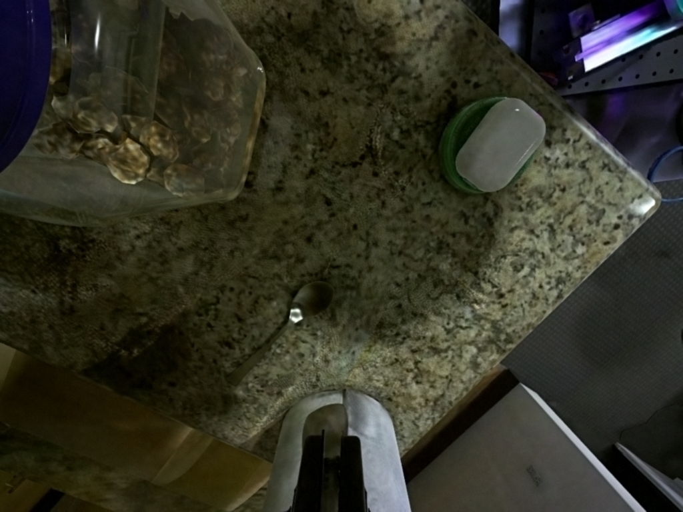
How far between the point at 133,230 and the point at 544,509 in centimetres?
167.7

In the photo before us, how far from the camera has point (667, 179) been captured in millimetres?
439

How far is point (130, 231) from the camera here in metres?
0.228

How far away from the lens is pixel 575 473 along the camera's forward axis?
3.280ft

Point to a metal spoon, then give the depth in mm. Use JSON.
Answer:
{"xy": [308, 307], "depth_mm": 247}

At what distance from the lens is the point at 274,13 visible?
0.182 meters

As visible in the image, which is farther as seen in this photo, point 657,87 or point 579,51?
point 657,87

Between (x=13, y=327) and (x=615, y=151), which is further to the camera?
(x=13, y=327)

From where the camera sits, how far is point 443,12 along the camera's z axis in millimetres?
182

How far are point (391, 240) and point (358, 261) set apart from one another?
37 mm

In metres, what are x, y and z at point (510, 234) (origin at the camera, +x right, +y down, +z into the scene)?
(0.159, -0.020, 0.232)

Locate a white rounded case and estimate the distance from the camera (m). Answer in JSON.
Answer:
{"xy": [504, 149], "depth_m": 0.176}

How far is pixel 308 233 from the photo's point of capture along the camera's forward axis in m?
0.230

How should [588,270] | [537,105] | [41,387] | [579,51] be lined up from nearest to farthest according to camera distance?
[537,105] → [588,270] → [579,51] → [41,387]

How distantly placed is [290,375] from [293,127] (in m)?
0.252

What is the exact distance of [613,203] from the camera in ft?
0.736

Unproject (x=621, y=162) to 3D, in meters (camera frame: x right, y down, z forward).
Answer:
(0.243, -0.081, 0.214)

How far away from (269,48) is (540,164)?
0.242 metres

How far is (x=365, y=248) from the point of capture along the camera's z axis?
0.770 feet
